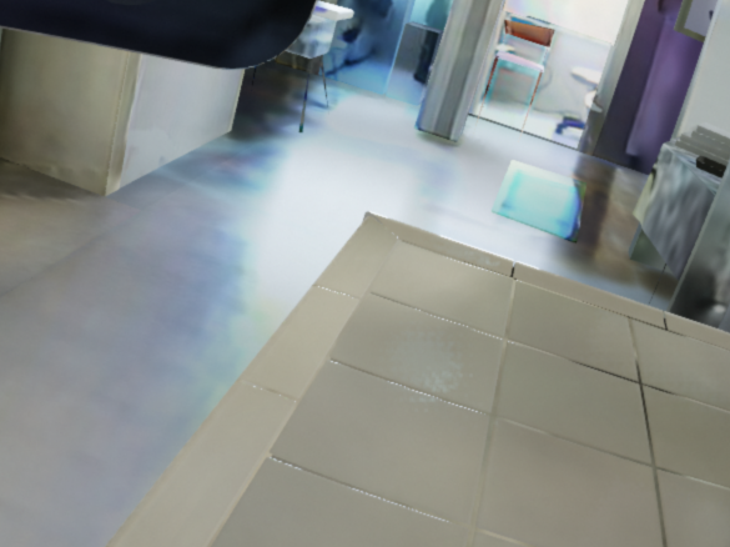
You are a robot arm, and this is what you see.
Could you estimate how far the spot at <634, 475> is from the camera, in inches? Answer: Around 18.5 in.
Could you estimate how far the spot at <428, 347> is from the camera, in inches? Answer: Around 21.9 in.
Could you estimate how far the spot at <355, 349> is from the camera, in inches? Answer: Around 20.8 in.
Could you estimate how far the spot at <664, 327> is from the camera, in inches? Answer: Around 27.6 in.
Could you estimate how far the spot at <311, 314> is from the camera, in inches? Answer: Around 21.9 in.
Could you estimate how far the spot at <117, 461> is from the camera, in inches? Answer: Around 64.9 in.
